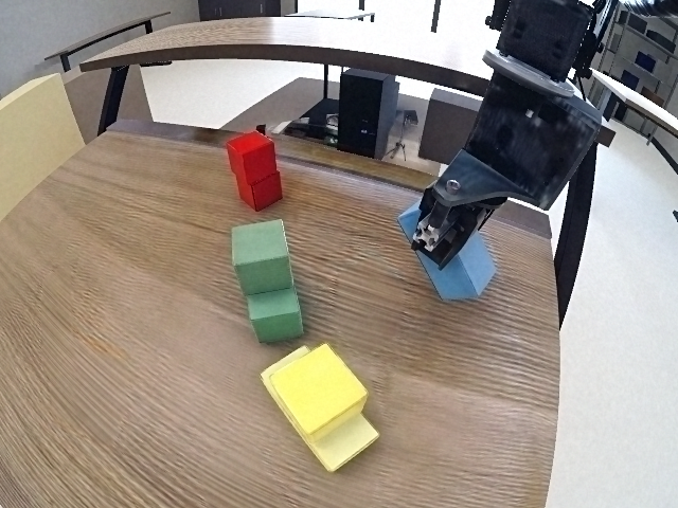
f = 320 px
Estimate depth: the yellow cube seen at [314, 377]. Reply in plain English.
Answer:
Around 11.9 cm.
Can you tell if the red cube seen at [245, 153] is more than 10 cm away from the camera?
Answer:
Yes.
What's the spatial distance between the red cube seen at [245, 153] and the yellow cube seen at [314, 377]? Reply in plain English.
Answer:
17.3 cm
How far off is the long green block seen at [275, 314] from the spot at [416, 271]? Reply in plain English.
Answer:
The distance is about 11.3 cm.
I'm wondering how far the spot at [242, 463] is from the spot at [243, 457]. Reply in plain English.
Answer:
Around 0.3 cm, point to point.
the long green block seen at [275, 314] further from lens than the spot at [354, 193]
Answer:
No.
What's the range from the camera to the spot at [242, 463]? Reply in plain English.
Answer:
Around 14.0 cm.
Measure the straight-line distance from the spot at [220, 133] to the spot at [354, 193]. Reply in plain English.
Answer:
Straight line: 19.6 cm.
